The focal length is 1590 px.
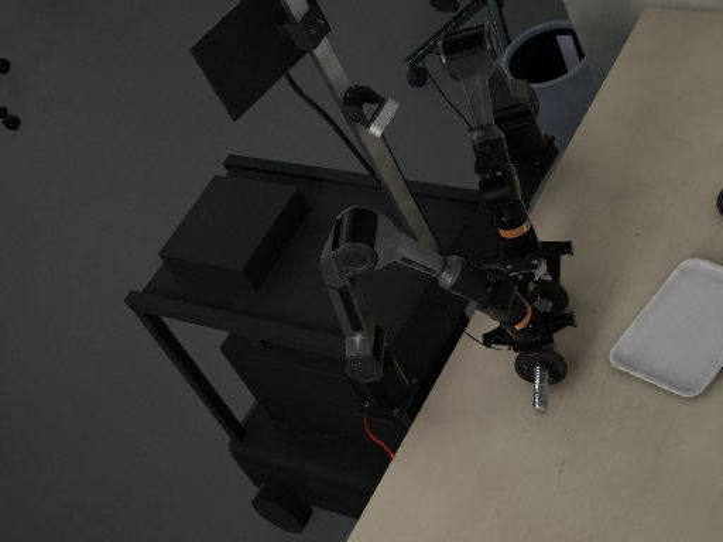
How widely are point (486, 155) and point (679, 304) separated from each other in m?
0.431

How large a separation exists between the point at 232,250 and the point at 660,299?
0.900 meters

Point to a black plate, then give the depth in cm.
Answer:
[541, 356], 272.6 cm

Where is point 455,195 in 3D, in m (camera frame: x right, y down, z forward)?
(0.187, -0.150, 3.173)

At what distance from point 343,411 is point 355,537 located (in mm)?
716

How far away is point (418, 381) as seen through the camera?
2.844 m

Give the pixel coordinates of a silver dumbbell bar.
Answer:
[542, 408]

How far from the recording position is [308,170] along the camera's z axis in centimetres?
340.9

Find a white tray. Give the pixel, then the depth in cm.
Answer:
(672, 329), 275.8 cm

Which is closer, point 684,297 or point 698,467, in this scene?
point 698,467

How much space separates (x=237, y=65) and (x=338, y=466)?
1204mm

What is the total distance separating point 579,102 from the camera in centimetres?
415.1

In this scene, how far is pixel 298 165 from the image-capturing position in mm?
3432

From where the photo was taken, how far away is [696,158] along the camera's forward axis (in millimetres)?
3010

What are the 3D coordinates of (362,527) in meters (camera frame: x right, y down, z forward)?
(0.001, 0.441, 2.746)

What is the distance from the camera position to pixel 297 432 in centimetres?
364.6

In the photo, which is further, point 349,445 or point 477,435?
point 349,445

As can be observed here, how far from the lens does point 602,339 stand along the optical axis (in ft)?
9.222

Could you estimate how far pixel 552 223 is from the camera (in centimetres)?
304.7

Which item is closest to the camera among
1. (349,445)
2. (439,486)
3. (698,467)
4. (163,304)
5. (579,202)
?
(698,467)
